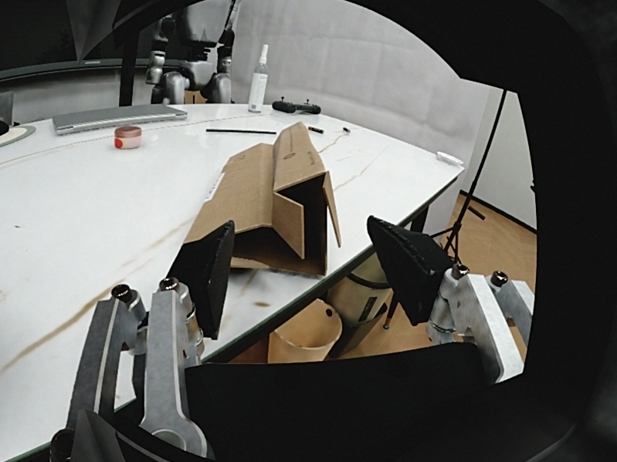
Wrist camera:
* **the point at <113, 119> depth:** 44.8 cm
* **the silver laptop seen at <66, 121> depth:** 40.0 cm
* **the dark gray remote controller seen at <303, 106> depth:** 98.2 cm
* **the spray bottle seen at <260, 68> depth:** 75.4 cm
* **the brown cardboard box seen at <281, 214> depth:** 16.0 cm
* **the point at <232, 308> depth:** 16.0 cm
